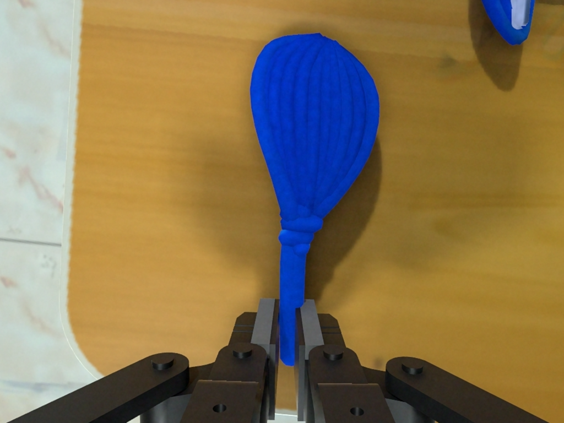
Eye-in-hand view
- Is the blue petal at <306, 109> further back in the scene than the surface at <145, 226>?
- No.
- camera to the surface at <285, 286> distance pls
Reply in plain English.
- 14.1 centimeters.
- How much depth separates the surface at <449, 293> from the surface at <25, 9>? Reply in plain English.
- By about 45.0 centimeters.
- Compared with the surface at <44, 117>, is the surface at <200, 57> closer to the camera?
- Yes.
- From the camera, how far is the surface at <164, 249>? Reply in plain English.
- The surface at <164, 249> sits about 16.5 centimeters away.
